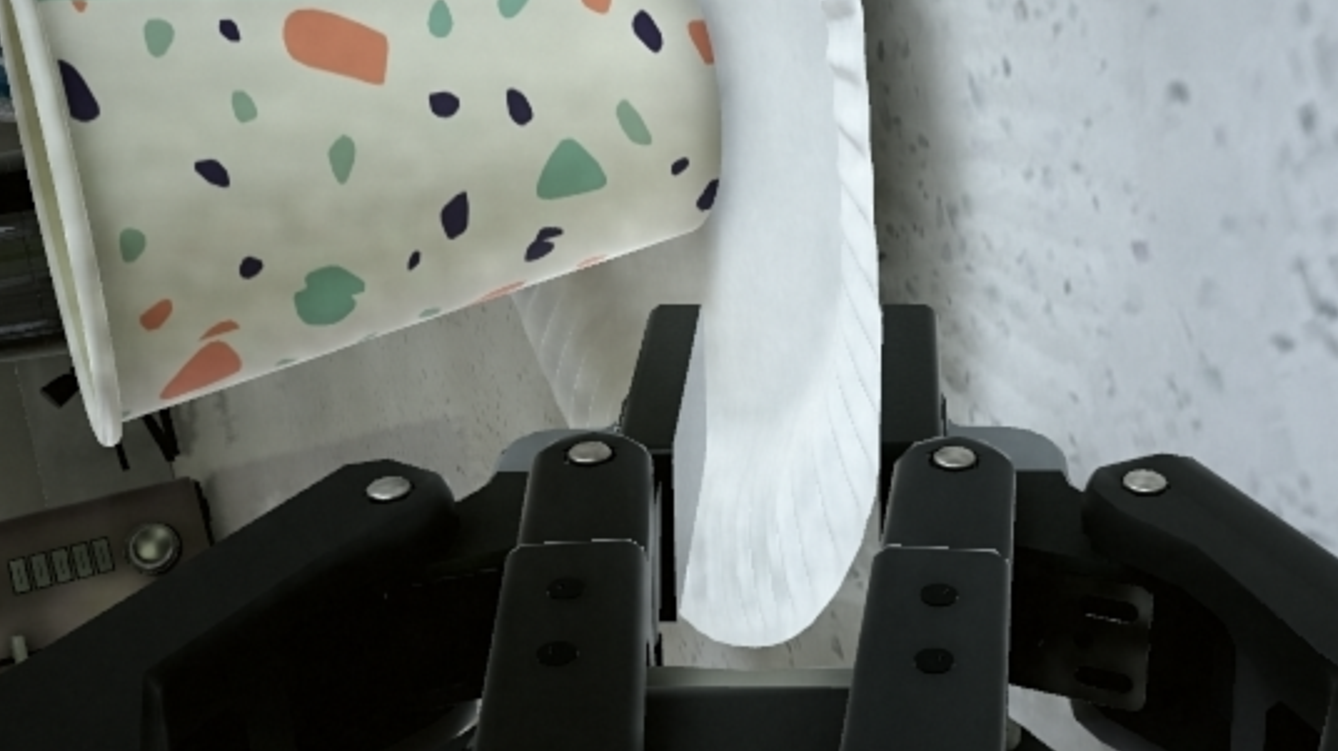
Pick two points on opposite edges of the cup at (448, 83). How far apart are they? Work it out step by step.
Physical span: about 13.1 cm
Endpoints: (27, 177), (706, 26)
Apparent span = sqrt((706 - 27)^2 + (177 - 26)^2) = 696 px
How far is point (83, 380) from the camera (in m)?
0.32
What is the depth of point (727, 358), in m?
0.34
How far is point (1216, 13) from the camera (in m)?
0.20
